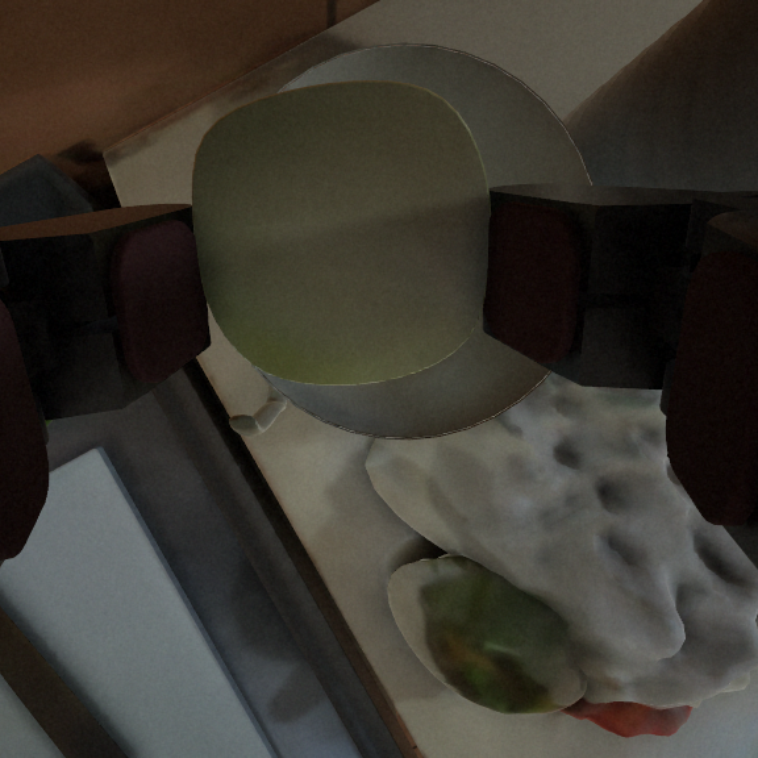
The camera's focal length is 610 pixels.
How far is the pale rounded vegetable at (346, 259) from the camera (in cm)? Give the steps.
Physical size ≈ 6.5 cm
Endpoints: (327, 82), (360, 384)
Size in the image = √((360 − 327)² + (384 − 82)²) = 304 px
Depth = focal length × physical size / size in the image = 610 × 6.5 / 304 = 13.0 cm
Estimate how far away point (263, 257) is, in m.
0.134
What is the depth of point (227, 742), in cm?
41.8
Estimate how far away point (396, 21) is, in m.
0.362
